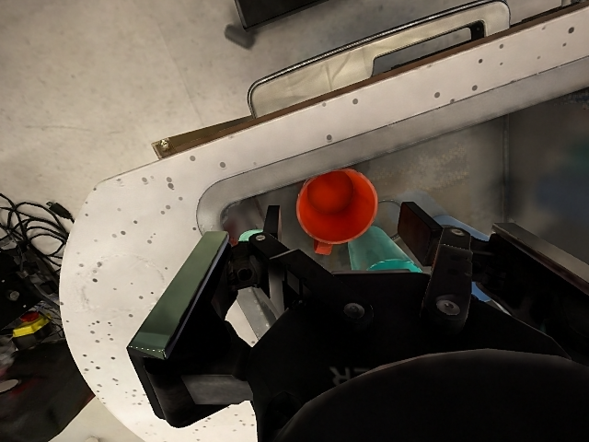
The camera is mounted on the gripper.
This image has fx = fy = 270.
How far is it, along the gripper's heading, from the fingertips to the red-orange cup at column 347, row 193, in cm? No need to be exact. Roughly 6 cm ahead of the tips.
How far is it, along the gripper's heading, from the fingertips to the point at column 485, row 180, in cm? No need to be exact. Roughly 6 cm ahead of the tips.
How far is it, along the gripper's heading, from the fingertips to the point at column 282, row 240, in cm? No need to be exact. Roughly 6 cm ahead of the tips.
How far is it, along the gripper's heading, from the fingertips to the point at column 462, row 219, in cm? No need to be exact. Roughly 6 cm ahead of the tips.
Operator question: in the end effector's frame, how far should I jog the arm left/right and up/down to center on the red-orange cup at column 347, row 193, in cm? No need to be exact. The gripper should go 2 cm right and 1 cm down.
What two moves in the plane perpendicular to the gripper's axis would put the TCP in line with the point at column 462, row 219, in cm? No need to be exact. To line the gripper up with the point at column 462, row 219 in its own frame, it should move 12 cm right and 4 cm down.
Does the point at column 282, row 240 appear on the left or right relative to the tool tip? Left, I think.
